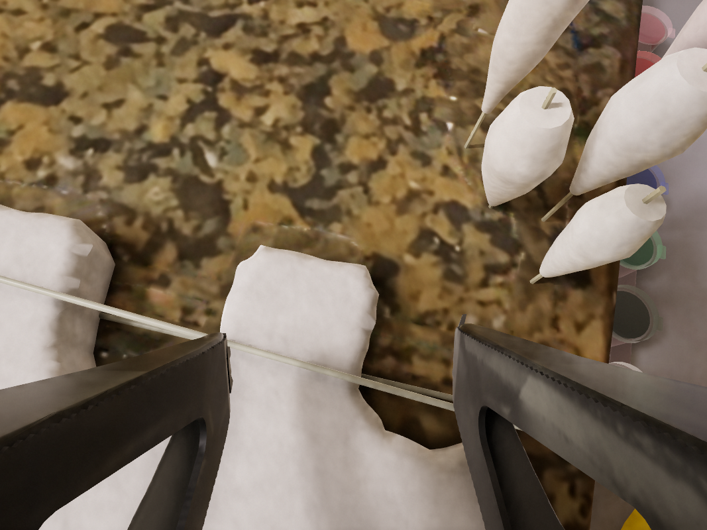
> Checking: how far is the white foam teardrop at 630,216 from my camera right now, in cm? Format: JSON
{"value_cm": 9.9}
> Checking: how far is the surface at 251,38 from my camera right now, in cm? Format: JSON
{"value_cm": 17.9}
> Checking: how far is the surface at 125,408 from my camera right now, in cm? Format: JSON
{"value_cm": 4.8}
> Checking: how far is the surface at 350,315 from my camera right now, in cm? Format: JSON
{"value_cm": 12.2}
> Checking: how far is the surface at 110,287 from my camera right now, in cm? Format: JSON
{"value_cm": 14.0}
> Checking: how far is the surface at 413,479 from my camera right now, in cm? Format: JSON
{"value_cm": 10.9}
